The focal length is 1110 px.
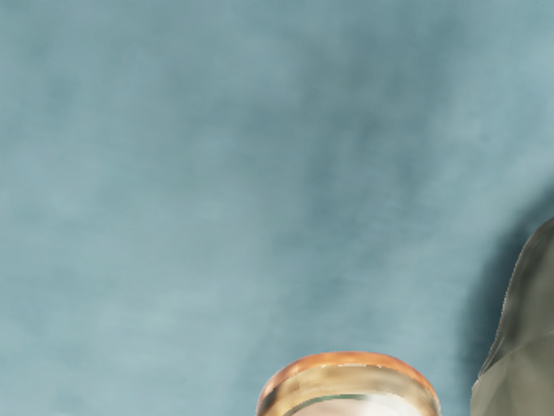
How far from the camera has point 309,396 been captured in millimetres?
207

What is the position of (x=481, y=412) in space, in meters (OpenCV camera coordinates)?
(0.051, 0.051, 0.275)

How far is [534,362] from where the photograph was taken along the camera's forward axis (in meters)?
0.27

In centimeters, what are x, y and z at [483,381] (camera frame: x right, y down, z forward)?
(5.0, 4.2, 26.6)

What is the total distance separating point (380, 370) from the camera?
20.9cm

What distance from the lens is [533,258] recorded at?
0.821 ft

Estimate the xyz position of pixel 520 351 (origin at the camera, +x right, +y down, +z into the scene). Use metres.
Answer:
(0.060, 0.035, 0.271)

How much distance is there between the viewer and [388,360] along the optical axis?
0.21 metres

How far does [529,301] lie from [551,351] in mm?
32

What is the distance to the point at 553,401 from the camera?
0.28m

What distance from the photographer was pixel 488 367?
25.5 cm

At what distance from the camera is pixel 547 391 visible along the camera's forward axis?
0.912ft

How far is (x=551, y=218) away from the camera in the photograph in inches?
10.04
